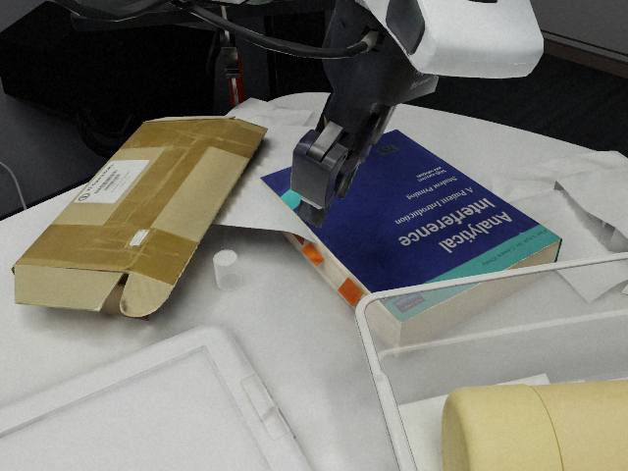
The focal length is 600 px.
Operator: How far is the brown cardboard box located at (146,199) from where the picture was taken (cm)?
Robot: 58.4 cm.
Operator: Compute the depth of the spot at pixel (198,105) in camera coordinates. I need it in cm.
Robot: 157.5 cm.
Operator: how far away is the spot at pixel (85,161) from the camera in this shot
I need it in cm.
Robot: 179.6 cm.
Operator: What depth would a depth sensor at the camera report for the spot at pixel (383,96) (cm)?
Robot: 34.8 cm.
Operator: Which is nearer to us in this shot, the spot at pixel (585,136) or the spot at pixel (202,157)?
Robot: The spot at pixel (202,157).
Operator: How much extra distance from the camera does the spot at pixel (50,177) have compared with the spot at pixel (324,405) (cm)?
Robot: 127.1 cm.
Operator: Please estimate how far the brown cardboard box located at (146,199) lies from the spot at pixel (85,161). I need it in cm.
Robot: 133.1 cm.
